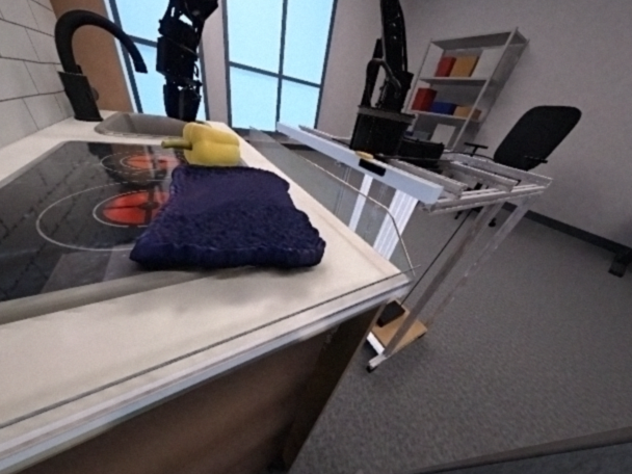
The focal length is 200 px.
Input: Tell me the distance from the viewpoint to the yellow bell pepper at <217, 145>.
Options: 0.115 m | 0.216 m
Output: 0.216 m
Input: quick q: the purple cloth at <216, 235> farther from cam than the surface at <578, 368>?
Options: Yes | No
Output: No
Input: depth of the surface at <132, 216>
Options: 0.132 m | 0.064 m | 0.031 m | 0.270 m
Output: 0.132 m
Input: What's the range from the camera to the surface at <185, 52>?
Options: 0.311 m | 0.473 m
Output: 0.311 m
